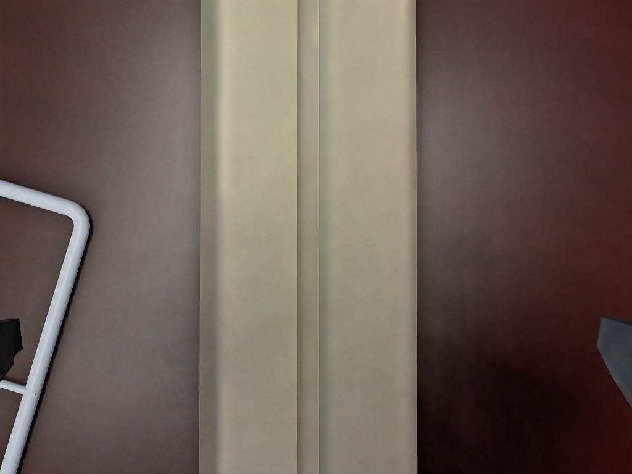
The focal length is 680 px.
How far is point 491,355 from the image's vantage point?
0.18 metres

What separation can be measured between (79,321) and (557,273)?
0.427 feet

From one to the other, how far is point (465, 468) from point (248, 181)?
0.10 m

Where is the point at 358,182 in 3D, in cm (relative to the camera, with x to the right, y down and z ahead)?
(1.0, -1.3, 16.5)

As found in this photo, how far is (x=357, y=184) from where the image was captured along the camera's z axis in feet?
0.54

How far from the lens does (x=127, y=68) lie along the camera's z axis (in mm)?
188

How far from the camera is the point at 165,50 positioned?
18.8 cm

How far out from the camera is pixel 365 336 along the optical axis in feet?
0.54

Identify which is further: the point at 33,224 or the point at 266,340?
the point at 33,224

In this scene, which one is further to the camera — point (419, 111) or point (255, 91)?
point (419, 111)

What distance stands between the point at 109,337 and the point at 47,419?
2.8 centimetres

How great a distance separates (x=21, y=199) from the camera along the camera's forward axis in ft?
0.60

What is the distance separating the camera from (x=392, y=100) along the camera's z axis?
0.17 metres

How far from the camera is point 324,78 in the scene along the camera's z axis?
6.51 inches

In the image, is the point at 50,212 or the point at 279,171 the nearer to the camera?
the point at 279,171

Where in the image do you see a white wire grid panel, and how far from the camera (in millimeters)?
[27,405], 181 millimeters

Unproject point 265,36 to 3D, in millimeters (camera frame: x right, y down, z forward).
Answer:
(-12, -48, 166)

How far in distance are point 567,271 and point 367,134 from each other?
6.9cm
